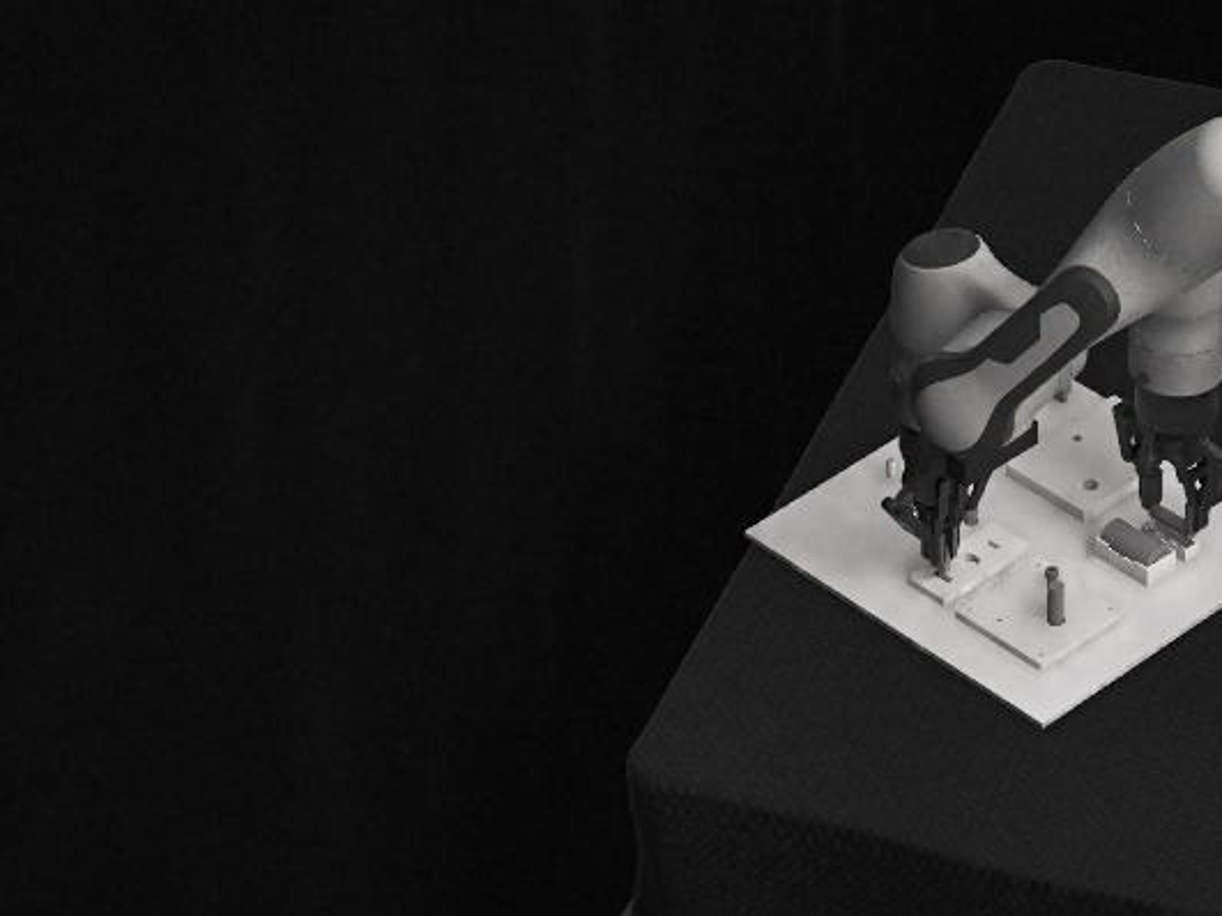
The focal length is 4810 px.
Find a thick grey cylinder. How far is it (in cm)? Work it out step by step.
Pixel: (1138, 546)
Edges: (1105, 527), (1159, 559)
Apparent span = √((1159 − 1105)² + (559 − 527)²) = 63 px
Real span ≈ 6.1 cm
Distance = focal length × real span / apparent span = 4810 × 6.1 / 63 = 465.7 cm
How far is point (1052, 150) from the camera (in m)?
4.970
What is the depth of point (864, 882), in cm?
420.8
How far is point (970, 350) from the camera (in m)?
4.076
